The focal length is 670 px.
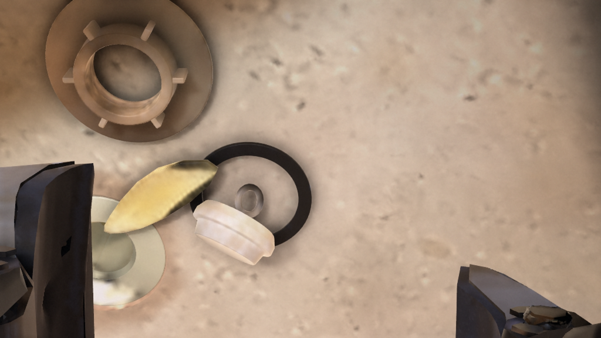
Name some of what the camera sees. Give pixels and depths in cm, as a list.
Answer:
- ring nut [129,124]: 24.1 cm
- stopper [224,231]: 24.6 cm
- black washer [289,230]: 27.5 cm

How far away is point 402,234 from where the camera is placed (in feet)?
0.908

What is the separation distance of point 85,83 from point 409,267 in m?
0.150

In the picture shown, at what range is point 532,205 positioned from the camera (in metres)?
0.258

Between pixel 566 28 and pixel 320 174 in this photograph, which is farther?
pixel 320 174

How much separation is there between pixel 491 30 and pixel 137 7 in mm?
121

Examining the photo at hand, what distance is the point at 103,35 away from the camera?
22.5 centimetres

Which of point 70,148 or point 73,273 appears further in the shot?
point 70,148

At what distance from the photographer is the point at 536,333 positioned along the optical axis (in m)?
0.068

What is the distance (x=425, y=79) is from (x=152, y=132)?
0.341 feet

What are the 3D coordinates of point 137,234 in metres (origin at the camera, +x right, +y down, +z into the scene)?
(-0.069, 0.028, 0.283)

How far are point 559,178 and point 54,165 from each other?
0.200 meters

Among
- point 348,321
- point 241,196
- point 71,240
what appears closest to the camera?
point 71,240

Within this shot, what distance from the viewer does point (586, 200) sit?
0.809 ft

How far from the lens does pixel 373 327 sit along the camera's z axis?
29.7 cm

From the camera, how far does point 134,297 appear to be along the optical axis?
296 millimetres

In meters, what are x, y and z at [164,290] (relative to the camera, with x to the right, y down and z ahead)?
(-0.060, 0.054, 0.295)

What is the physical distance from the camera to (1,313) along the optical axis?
6.5 cm
